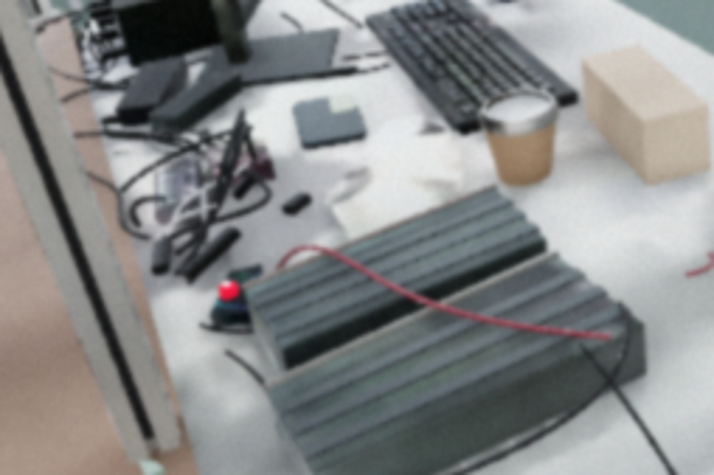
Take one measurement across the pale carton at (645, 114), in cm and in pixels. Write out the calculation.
Real size ≈ 10.2 cm
Edge pixels: (610, 145), (682, 82)
Size in the image = √((682 − 610)² + (145 − 82)²) = 96 px
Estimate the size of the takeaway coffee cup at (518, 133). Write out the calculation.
Real size ≈ 10.0 cm
Edge pixels: (518, 90), (518, 185)
Size in the image = 185 − 90 = 95 px
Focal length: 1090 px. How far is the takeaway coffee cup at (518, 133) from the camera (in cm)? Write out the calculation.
Depth = focal length × real size / size in the image = 1090 × 10.0 / 95 = 114.7 cm
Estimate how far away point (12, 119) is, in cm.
67.2
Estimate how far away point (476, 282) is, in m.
0.89
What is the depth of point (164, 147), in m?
1.29
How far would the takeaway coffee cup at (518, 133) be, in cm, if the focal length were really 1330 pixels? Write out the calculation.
Depth = focal length × real size / size in the image = 1330 × 10.0 / 95 = 140.0 cm
